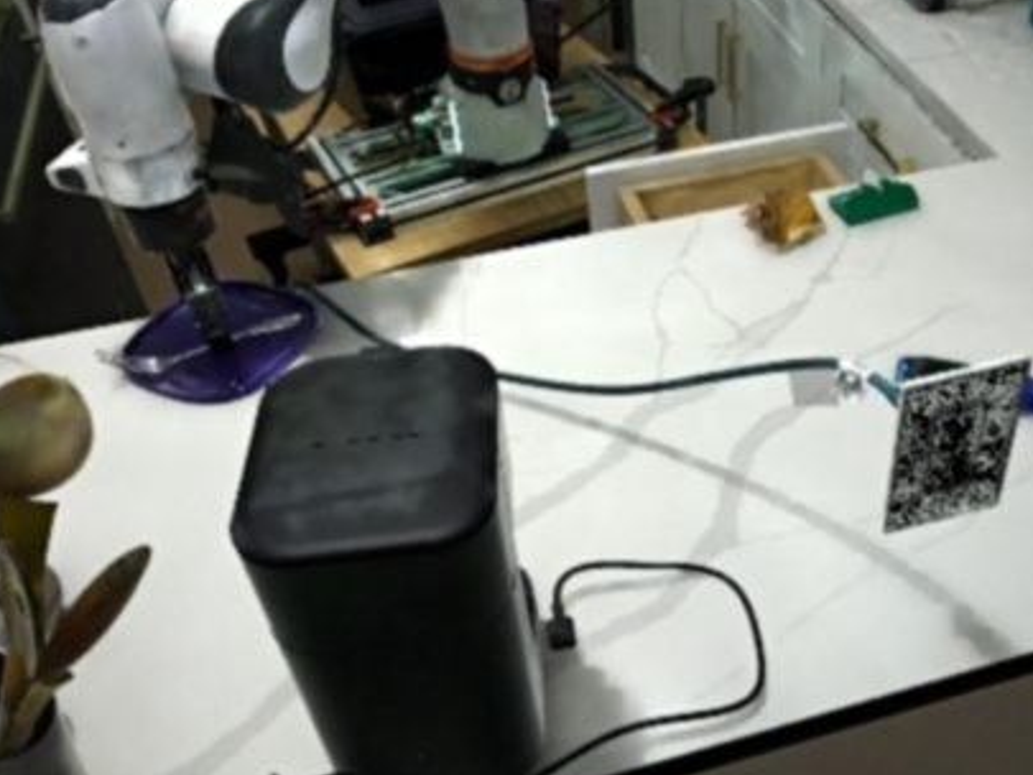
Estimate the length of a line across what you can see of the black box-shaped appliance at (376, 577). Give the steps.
True size ≈ 14.3 cm
Endpoints: (257, 598), (517, 553)
Apparent size = sqrt((517 - 257)^2 + (598 - 553)^2) = 264 px
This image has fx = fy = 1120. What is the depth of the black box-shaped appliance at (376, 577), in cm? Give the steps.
Depth = focal length * true size / apparent size = 1120 * 14.3 / 264 = 60.7 cm
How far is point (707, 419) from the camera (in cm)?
101.9
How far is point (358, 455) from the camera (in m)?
0.64
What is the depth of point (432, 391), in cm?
67.6
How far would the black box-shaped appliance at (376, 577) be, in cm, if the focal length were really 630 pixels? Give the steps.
Depth = focal length * true size / apparent size = 630 * 14.3 / 264 = 34.1 cm
